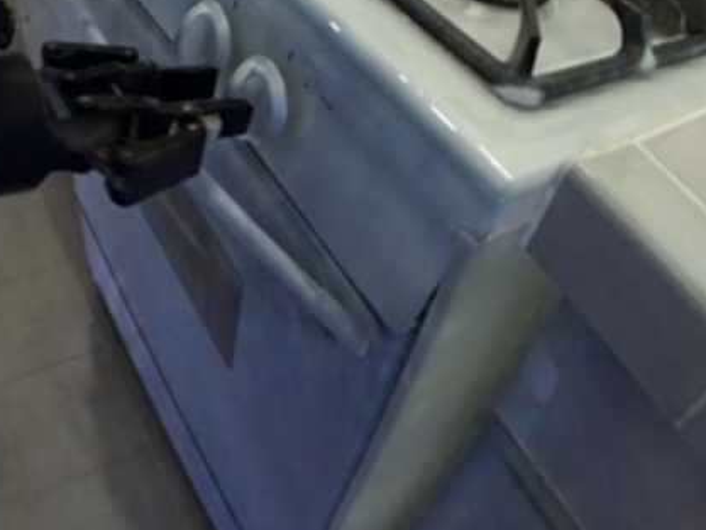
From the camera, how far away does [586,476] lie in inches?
16.23

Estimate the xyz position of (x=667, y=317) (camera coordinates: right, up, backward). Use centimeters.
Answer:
(13.3, -2.2, -29.4)

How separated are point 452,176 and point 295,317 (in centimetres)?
21.5

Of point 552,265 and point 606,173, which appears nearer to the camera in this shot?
point 606,173

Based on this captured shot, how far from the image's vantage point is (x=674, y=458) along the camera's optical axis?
347 mm

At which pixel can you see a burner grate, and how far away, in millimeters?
(635,46), 410 millimeters

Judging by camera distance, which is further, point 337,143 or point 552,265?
point 337,143

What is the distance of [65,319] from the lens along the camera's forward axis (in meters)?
1.300

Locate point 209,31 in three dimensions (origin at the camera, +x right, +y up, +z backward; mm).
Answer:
(-92, 154, -466)

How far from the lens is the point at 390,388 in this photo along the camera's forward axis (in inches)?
17.97

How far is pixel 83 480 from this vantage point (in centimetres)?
110.7

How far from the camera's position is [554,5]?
0.482m

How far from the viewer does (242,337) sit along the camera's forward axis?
631 mm

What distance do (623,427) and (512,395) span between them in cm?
9.5

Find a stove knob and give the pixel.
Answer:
(188, 49)

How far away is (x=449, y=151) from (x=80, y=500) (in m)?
0.978

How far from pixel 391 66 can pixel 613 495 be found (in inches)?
10.44

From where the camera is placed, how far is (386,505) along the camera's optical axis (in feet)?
2.014

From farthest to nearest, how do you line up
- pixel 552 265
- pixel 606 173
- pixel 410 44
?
pixel 410 44, pixel 552 265, pixel 606 173
